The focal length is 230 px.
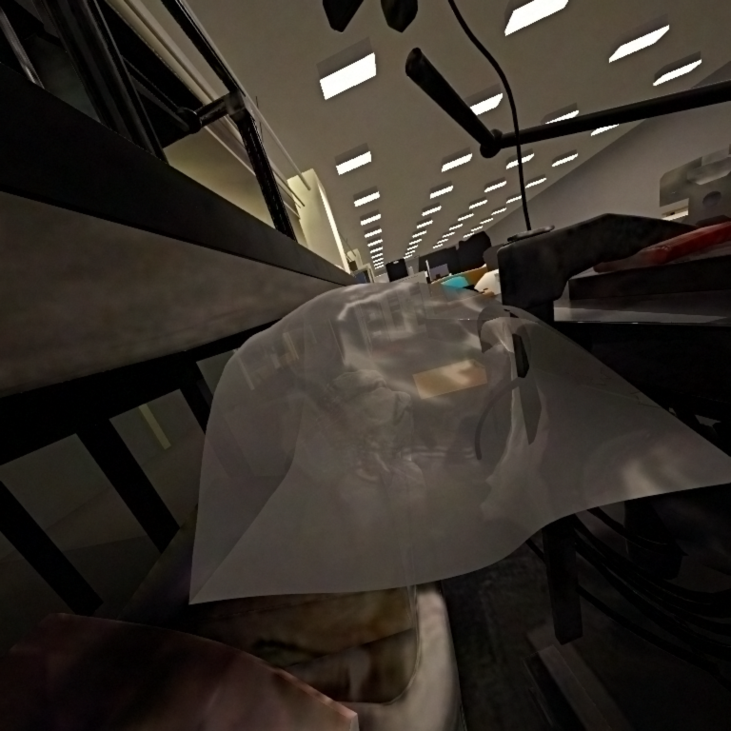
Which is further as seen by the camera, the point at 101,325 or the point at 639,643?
the point at 639,643

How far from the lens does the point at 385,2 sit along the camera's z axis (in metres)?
0.276

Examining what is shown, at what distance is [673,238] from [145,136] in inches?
17.00

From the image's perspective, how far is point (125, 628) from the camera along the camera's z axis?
0.594 feet

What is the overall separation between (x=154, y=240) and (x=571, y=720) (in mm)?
806

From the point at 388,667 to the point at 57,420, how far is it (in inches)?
28.45

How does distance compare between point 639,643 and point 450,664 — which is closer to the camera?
point 450,664

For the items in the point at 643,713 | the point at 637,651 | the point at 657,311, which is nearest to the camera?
the point at 657,311

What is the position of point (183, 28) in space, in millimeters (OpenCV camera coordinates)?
(-315, -582, 396)

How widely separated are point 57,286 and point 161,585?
280 millimetres

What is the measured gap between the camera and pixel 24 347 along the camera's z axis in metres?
0.167

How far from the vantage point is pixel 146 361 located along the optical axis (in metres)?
0.660

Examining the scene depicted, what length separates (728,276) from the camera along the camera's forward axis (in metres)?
0.087

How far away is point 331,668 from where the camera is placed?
20.4 centimetres

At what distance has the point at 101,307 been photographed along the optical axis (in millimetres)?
138

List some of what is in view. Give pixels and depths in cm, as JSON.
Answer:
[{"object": "clear bag", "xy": [318, 457], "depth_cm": 15.7}]

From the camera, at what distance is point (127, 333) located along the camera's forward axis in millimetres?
230

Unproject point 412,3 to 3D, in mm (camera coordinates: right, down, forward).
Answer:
(57, -438, 277)
